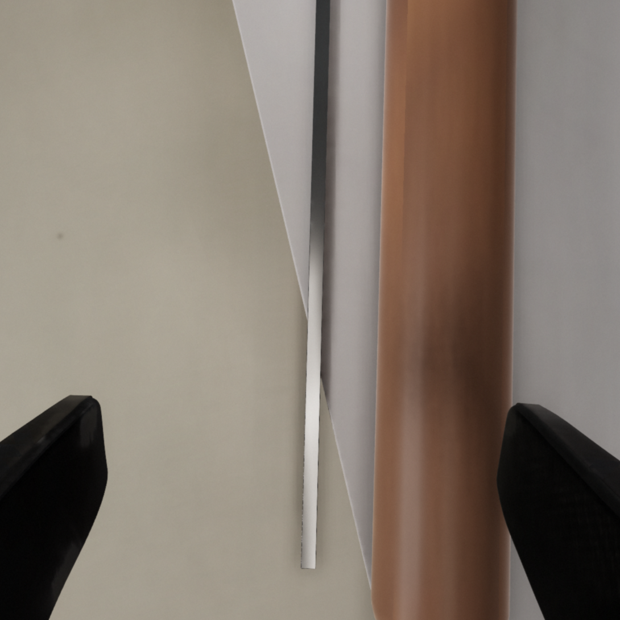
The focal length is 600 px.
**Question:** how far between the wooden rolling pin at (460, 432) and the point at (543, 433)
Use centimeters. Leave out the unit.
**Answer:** 6.0

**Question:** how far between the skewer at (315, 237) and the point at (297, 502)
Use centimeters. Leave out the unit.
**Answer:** 9.6

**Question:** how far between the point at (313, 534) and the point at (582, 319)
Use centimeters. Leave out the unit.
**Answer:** 11.7

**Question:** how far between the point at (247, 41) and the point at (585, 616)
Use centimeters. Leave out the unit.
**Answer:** 19.7

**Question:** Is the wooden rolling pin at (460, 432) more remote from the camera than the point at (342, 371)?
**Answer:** No.

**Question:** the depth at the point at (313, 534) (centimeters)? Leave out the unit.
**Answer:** 20.0

